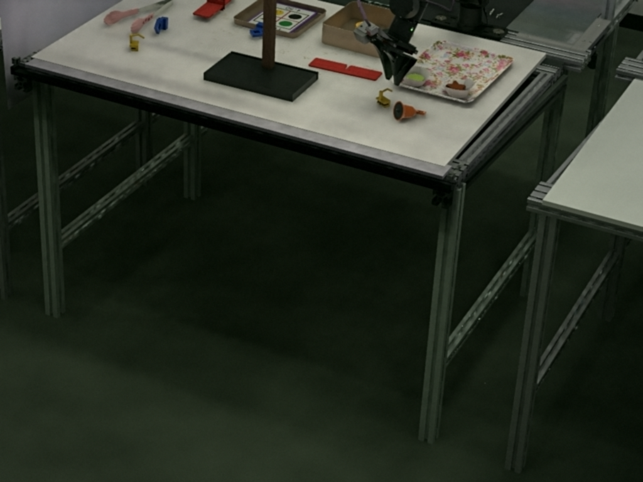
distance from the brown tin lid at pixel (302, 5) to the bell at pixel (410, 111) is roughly 0.7m
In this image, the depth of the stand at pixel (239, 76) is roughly 3.7m.
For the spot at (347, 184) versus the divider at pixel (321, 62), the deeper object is the spot at (347, 184).
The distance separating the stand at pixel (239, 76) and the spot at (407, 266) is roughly 1.0m.
